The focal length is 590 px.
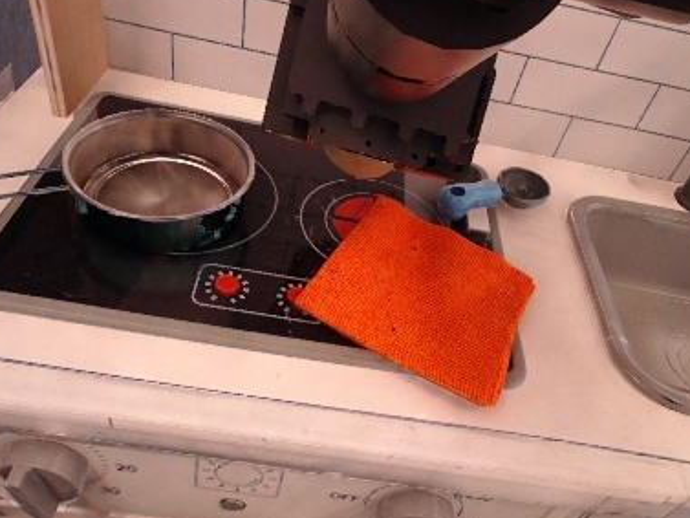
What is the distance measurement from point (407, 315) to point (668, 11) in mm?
229

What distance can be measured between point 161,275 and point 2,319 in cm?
7.2

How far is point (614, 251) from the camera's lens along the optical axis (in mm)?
446

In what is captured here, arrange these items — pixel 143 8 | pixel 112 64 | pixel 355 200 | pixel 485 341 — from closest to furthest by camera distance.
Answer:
1. pixel 485 341
2. pixel 355 200
3. pixel 143 8
4. pixel 112 64

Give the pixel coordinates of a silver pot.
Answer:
(160, 178)

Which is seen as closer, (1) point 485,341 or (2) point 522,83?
(1) point 485,341

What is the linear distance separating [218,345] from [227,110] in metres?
0.211

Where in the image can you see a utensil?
[524, 189]

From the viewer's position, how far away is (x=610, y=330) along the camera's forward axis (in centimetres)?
32.9

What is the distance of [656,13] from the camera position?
0.088 meters

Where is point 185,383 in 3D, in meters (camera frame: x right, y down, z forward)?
(-0.070, 0.055, 0.265)

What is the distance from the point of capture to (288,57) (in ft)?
0.839

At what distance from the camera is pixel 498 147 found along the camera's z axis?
46.4 cm

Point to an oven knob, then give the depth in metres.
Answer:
(423,513), 0.282 metres

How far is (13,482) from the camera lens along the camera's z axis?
0.267 m

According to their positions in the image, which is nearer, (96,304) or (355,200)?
(96,304)

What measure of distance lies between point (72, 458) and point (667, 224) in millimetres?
411

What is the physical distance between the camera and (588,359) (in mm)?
317

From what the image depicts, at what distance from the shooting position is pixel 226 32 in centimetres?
42.0

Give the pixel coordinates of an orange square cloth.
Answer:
(436, 279)

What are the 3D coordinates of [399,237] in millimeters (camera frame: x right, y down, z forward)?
(33, -13, 351)
